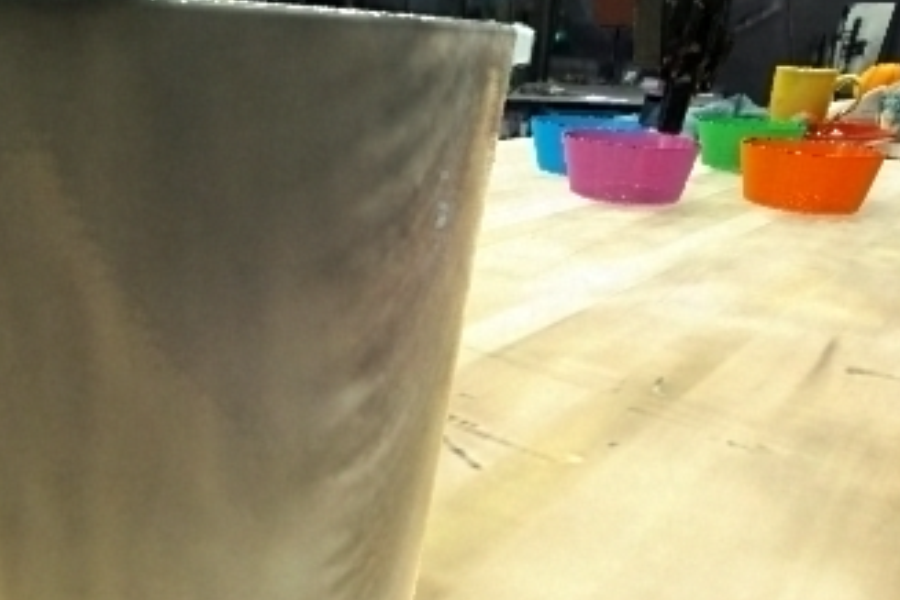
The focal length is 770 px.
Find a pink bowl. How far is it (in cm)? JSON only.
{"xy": [637, 180], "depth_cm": 62.0}
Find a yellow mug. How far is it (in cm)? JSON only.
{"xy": [796, 83], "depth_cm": 111.9}
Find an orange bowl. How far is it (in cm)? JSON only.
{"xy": [805, 174], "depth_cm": 62.8}
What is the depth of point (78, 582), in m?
0.101
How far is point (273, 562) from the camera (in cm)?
10.6
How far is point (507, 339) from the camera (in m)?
0.338
